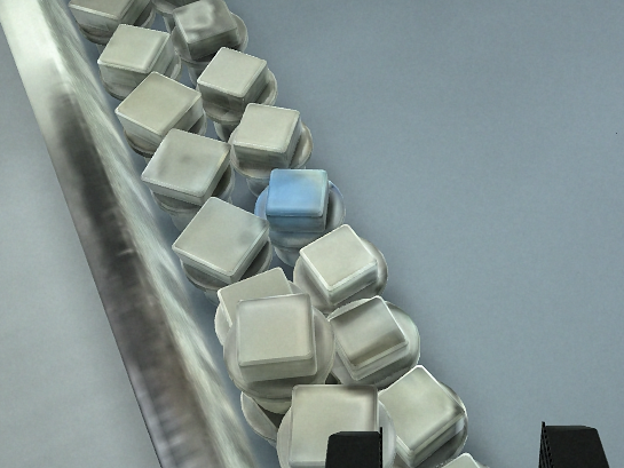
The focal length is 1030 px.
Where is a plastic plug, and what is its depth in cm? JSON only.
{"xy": [211, 247], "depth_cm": 28.8}
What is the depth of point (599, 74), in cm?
35.6
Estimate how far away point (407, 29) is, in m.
0.371
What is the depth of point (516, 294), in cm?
31.0
